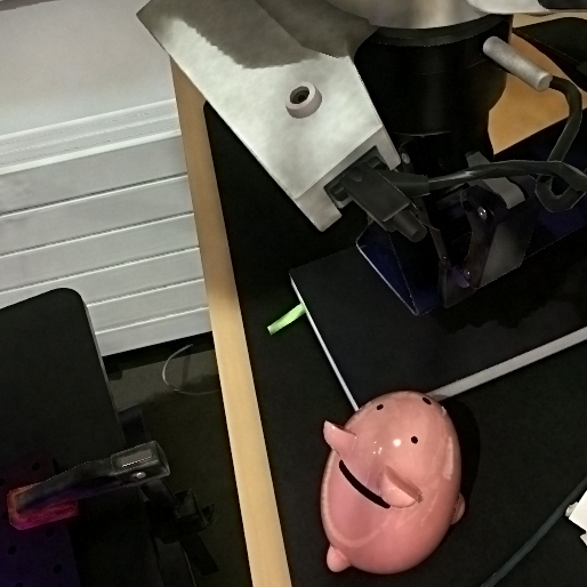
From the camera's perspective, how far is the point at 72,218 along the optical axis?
1.022 m

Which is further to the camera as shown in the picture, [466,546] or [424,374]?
[424,374]

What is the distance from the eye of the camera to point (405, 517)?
0.379m

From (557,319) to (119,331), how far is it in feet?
2.888

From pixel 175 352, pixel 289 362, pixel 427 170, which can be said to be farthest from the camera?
pixel 175 352

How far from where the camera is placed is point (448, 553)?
0.431 metres

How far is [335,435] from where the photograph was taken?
383 mm

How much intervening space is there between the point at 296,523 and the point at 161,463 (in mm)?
98

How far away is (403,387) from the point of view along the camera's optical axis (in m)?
0.478

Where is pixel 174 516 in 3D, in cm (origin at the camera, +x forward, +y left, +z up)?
(54.8, 8.8, -16.4)

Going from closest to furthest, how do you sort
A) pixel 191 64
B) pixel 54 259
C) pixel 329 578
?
pixel 191 64
pixel 329 578
pixel 54 259

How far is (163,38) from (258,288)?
0.984 feet

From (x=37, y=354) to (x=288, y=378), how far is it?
0.216 meters

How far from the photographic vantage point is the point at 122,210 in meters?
1.028

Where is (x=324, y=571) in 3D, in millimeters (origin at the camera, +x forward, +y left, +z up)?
(434, -19, -163)

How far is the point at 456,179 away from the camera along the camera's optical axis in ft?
0.726

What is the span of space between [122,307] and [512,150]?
89.2cm

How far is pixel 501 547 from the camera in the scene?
42.9 cm

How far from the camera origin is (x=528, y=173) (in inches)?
8.31

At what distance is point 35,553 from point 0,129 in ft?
2.407

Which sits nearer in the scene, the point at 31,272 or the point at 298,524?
the point at 298,524

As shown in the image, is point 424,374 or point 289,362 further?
point 289,362

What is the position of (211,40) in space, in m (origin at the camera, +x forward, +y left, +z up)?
(0.270, 0.030, 0.094)
